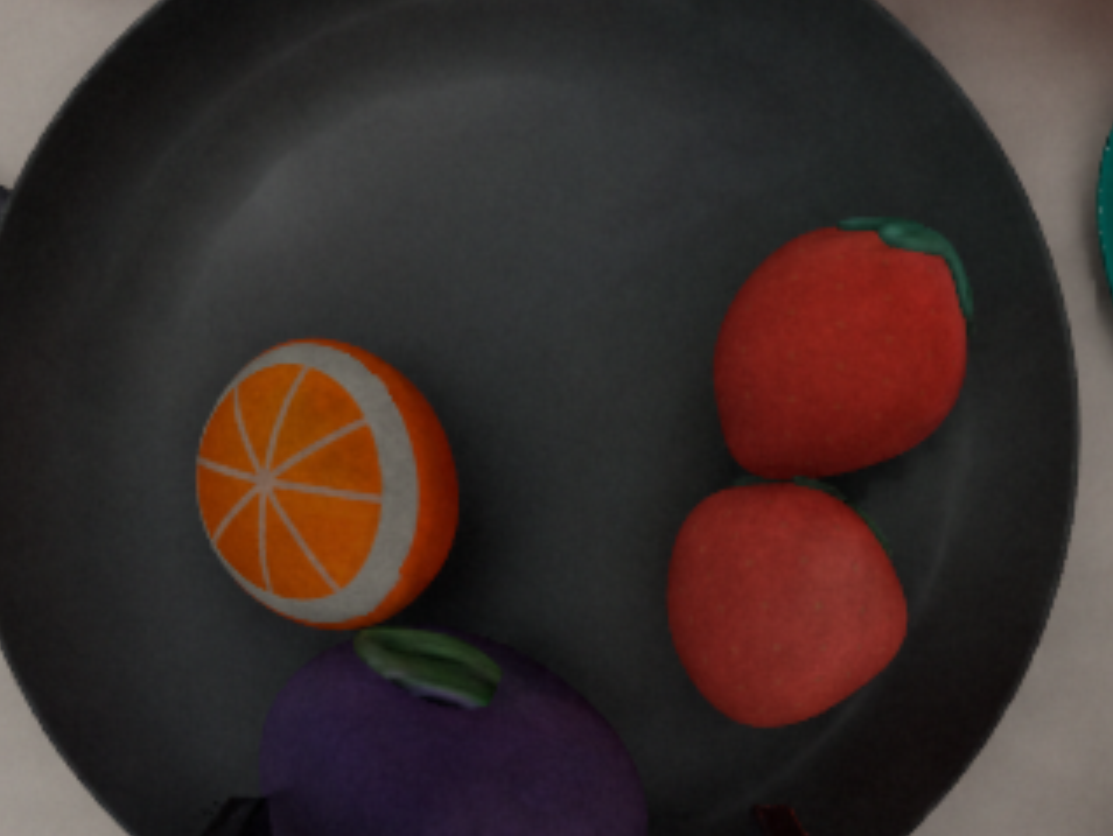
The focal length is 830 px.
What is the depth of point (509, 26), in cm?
18.1
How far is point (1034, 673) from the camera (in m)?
0.197
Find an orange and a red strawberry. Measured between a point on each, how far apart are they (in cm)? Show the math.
Orange: at (372, 498), depth ≈ 14.3 cm
Red strawberry: at (827, 323), depth ≈ 14.1 cm
Gap across the image ≈ 8.6 cm
Depth gap = 14.3 - 14.1 = 0.2 cm
Distance = sqrt(gap across the image^2 + depth gap^2) = sqrt(8.6^2 + 0.2^2) = 8.6 cm
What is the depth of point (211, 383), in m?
0.183
